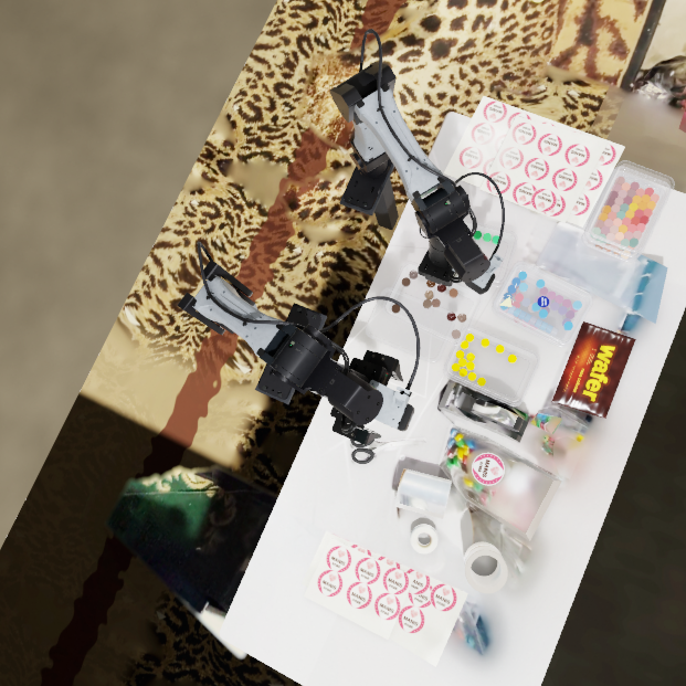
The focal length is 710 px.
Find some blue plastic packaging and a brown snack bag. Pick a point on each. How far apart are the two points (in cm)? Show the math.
Blue plastic packaging: at (651, 297), depth ≈ 144.4 cm
Brown snack bag: at (595, 351), depth ≈ 145.8 cm
Offset in the image plane ≈ 15.3 cm
Depth offset = 145.8 - 144.4 = 1.4 cm
Total distance = √(offset in the image plane² + depth offset²) = √(15.3² + 1.4²) = 15.4 cm
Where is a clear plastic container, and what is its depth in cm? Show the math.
Pixel: (635, 192)
Opposite edges: (613, 245), (648, 169)
Apparent size = √((648 - 613)² + (245 - 169)²) = 84 px
Actual size ≈ 17.5 cm
Distance = focal length · actual size / apparent size = 710 · 17.5 / 84 = 147.9 cm
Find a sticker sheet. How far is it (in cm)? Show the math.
Pixel: (348, 591)
Opposite edges: (317, 568), (401, 608)
Apparent size = √((401 - 317)² + (608 - 568)²) = 93 px
Actual size ≈ 18.8 cm
Distance = focal length · actual size / apparent size = 710 · 18.8 / 93 = 143.5 cm
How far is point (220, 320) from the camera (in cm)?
108.7
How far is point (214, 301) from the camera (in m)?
1.088
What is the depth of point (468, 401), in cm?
145.7
